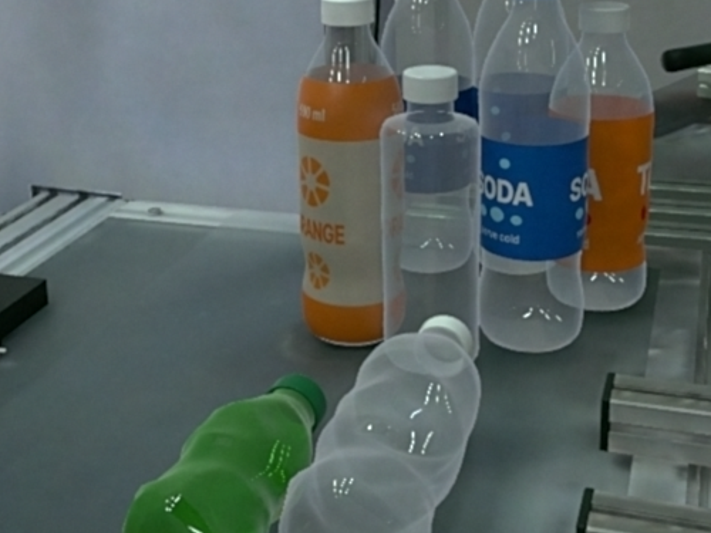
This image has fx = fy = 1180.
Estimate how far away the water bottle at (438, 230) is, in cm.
66.2
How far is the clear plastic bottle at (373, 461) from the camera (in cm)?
52.3
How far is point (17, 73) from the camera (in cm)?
101.7
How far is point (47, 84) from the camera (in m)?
1.010
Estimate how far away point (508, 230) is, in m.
0.681
